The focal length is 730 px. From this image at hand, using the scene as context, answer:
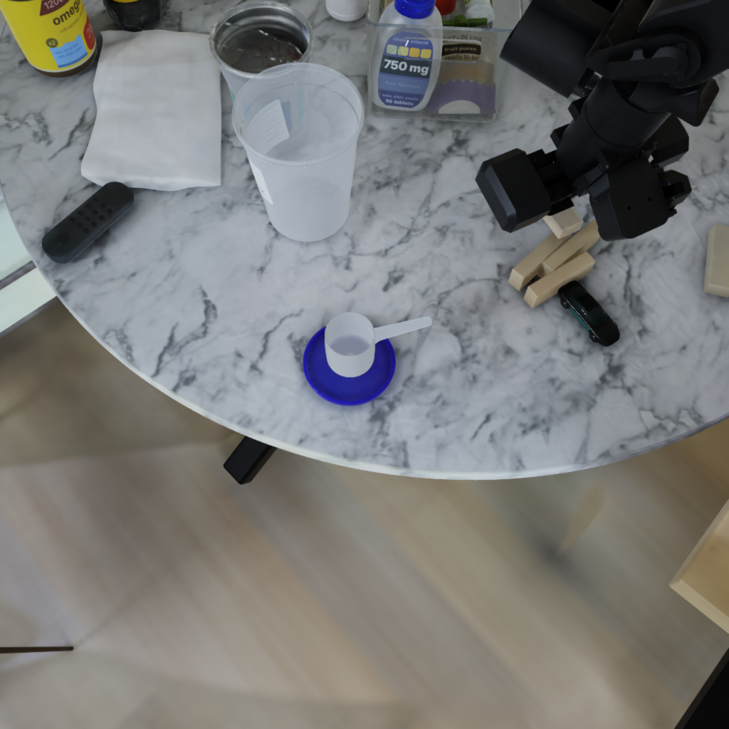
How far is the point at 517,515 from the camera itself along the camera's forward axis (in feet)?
4.439

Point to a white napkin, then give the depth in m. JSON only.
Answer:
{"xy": [149, 69], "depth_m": 0.835}

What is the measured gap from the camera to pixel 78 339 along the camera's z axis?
4.962ft

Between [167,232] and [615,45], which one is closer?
[615,45]

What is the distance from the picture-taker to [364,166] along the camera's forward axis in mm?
782

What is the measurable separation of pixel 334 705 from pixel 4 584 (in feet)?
2.053

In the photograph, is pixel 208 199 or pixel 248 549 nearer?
pixel 208 199

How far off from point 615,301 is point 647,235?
0.089m

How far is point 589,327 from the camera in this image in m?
0.689

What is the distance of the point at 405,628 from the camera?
1272 mm

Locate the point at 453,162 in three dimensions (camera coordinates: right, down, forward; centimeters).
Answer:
(9.5, -21.7, 78.5)

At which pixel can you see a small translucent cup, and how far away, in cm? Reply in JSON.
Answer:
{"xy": [357, 342], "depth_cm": 69.1}

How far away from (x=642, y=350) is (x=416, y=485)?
746 millimetres

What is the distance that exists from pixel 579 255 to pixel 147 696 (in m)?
1.021

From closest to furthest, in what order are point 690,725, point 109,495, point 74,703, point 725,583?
point 725,583
point 690,725
point 74,703
point 109,495

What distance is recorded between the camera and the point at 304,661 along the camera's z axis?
49.21 inches

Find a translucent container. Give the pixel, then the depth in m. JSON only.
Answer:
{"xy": [298, 134], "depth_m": 0.724}

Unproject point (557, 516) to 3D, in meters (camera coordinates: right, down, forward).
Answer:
(0.357, 0.282, 1.352)

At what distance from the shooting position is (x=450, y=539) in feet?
4.380

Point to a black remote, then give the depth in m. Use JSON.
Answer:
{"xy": [114, 204], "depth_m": 0.743}

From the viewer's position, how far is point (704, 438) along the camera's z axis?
1.413m
